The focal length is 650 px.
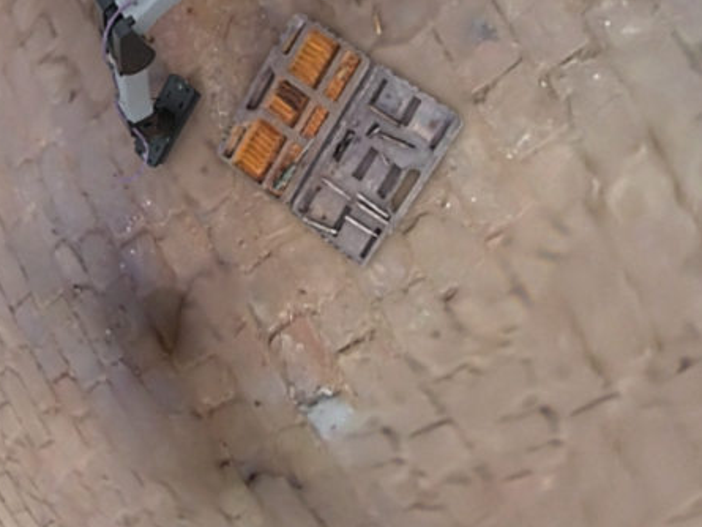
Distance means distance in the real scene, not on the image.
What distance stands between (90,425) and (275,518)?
0.576 meters

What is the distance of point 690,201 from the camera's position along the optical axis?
39.37 inches

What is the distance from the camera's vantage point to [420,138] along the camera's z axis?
3.754 feet

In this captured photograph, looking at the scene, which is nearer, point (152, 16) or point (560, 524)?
point (152, 16)

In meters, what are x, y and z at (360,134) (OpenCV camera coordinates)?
(0.017, -0.238, 1.186)

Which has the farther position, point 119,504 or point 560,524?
point 119,504

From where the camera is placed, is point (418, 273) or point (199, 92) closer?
point (418, 273)

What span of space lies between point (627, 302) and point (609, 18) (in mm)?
500

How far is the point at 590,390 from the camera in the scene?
3.705 feet

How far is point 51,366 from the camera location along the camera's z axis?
5.462ft

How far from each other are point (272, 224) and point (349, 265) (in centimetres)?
18.3

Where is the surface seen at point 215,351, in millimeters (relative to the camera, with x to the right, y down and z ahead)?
(-303, 199, 1425)

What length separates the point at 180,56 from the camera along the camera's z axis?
132.2cm

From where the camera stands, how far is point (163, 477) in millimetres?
1575

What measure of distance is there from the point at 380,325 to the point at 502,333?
23.7 cm

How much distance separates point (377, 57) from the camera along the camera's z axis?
3.803 ft

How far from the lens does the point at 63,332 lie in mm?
1615

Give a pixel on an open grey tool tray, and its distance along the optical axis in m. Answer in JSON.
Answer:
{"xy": [270, 152], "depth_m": 1.265}
